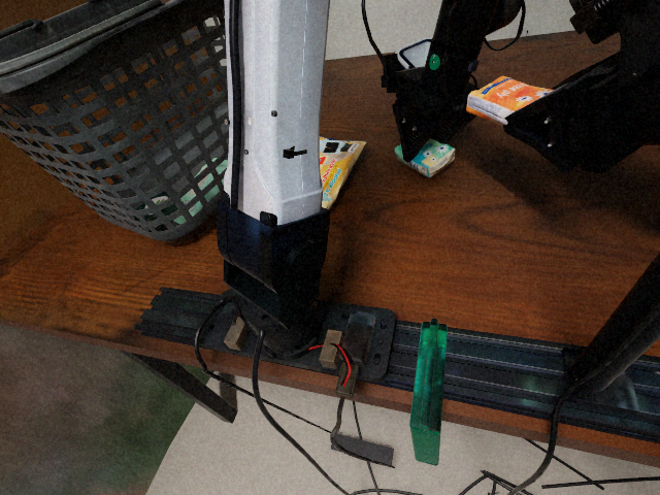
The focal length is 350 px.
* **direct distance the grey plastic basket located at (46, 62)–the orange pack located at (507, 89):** 42 centimetres.
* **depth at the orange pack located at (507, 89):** 35 centimetres.
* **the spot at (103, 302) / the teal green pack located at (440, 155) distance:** 51 centimetres.
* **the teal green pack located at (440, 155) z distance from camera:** 48 centimetres.
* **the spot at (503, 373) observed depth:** 29 centimetres.
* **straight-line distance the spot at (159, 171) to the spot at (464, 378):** 40 centimetres.
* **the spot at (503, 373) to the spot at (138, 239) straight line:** 54 centimetres.
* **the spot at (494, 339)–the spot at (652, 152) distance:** 36 centimetres.
